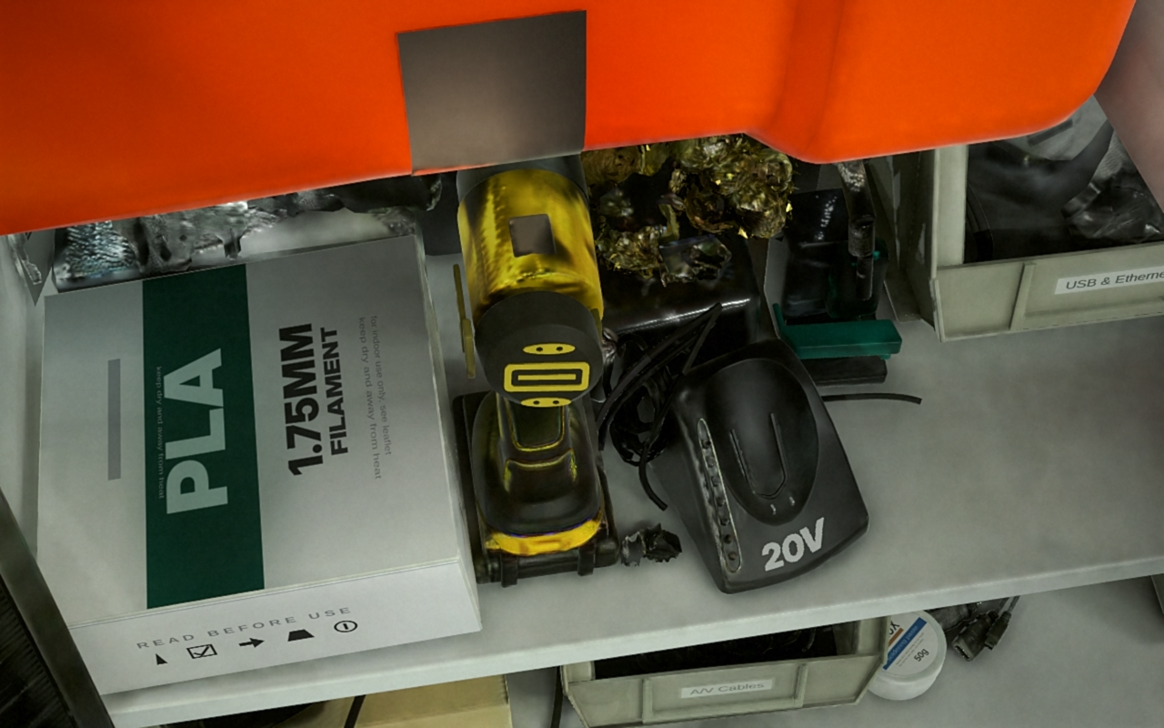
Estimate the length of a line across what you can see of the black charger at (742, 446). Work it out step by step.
Actual size ≈ 11.7 cm
Edges: (701, 364), (806, 573)
Size in pixels = √((806 - 701)² + (573 - 364)²) = 234 px
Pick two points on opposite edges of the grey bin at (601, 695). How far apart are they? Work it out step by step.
Actual size ≈ 20.3 cm
Edges: (572, 705), (887, 657)
Size in pixels = √((887 - 572)² + (705 - 657)²) = 319 px
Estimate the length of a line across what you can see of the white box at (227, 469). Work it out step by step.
Actual size ≈ 19.8 cm
Edges: (38, 501), (453, 431)
Size in pixels = √((453 - 38)² + (501 - 431)²) = 421 px
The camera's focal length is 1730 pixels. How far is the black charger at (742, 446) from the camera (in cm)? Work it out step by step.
Distance from the camera = focal length × actual size / size in pixels = 1730 × 11.7 / 234 = 86.5 cm
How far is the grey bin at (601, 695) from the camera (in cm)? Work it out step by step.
Distance from the camera = focal length × actual size / size in pixels = 1730 × 20.3 / 319 = 110.1 cm
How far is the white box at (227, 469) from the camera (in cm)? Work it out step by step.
Distance from the camera = focal length × actual size / size in pixels = 1730 × 19.8 / 421 = 81.4 cm
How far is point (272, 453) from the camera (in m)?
0.823
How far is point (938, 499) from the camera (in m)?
0.901
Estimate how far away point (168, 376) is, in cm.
85.4
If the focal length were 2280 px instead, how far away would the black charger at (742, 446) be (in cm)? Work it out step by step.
Distance from the camera = focal length × actual size / size in pixels = 2280 × 11.7 / 234 = 114.0 cm
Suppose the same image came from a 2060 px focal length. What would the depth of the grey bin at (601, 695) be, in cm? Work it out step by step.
Distance from the camera = focal length × actual size / size in pixels = 2060 × 20.3 / 319 = 131.1 cm
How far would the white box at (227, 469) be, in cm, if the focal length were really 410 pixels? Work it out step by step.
Distance from the camera = focal length × actual size / size in pixels = 410 × 19.8 / 421 = 19.3 cm
